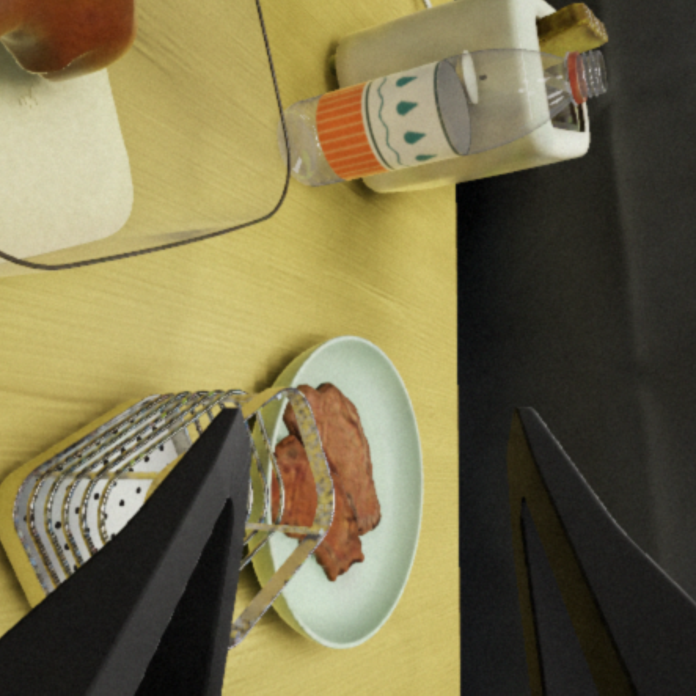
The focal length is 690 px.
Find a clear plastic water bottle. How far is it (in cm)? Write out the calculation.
Location: (327, 132)
Edge pixels: (435, 61), (455, 156)
Apparent size = √((455 - 435)² + (156 - 61)²) = 97 px
Real size ≈ 6.1 cm
Distance = focal length × real size / apparent size = 690 × 6.1 / 97 = 43.4 cm
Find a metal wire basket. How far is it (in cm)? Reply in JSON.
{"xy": [76, 476], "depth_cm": 25.9}
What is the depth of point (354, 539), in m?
0.492
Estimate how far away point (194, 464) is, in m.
0.101
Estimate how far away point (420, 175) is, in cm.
55.3
